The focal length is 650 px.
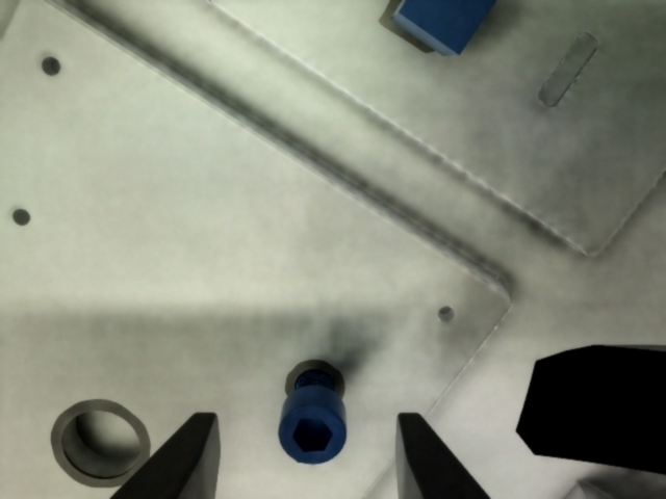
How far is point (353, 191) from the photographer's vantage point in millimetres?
129

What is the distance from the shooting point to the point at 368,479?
14.5 cm

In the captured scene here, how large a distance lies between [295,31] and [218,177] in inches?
1.22

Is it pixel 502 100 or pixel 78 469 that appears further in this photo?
pixel 78 469

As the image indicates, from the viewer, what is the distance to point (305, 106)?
5.19 inches

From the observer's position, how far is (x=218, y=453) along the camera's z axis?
12.2 centimetres

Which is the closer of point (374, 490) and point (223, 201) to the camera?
point (223, 201)

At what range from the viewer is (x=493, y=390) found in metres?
0.149

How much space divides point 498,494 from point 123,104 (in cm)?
12.2

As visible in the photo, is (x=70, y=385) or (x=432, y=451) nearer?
(x=432, y=451)

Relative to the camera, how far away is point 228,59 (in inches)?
5.09

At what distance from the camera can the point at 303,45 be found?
0.120 metres

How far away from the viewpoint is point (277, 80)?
0.130 meters

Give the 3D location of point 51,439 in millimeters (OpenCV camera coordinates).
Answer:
(-62, 41, 143)

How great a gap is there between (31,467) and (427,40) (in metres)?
0.123

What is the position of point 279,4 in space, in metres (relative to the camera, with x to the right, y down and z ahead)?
(-0.010, -0.044, 0.118)

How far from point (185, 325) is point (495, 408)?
0.238 ft

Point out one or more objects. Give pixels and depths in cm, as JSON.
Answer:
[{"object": "small blue bolt", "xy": [322, 438], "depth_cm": 12.6}]
